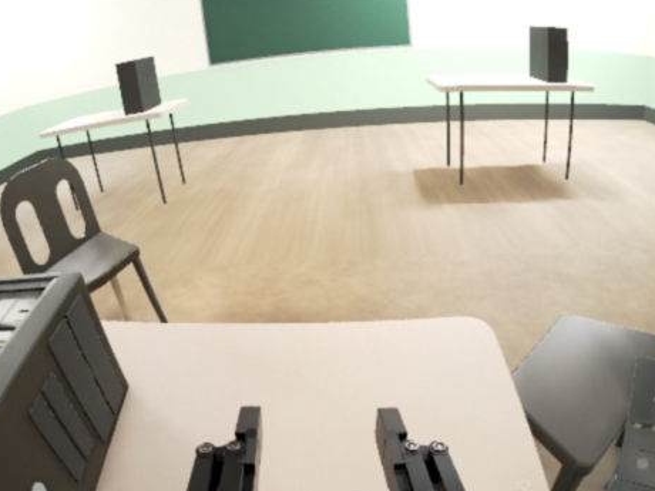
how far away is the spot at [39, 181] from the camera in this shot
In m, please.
About 1.410 m.
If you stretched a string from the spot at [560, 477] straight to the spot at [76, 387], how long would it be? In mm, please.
Best guess: 834 mm.
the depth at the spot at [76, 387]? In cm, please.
Close to 36.5 cm.
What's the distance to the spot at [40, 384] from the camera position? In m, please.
Depth: 0.309 m.
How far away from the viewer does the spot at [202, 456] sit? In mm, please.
Its depth is about 135 mm.
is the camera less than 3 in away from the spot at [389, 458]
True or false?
false
